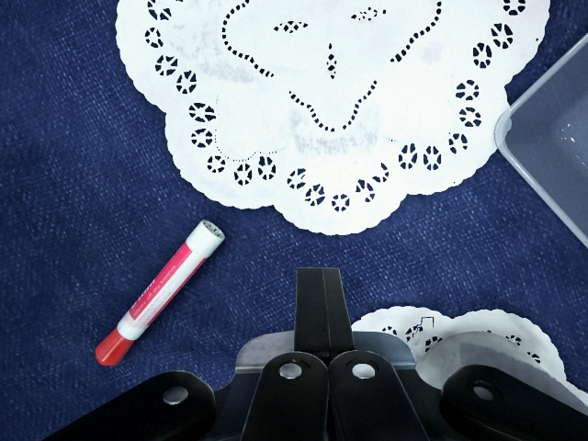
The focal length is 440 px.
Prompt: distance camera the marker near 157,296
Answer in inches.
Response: 11.0 inches.

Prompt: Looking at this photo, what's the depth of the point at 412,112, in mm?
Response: 268 millimetres.

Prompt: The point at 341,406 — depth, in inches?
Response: 2.6 inches.

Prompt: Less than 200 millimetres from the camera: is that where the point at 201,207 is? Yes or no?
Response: No.

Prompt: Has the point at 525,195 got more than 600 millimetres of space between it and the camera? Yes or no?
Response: No.

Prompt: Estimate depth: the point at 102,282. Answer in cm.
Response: 29.4 centimetres.

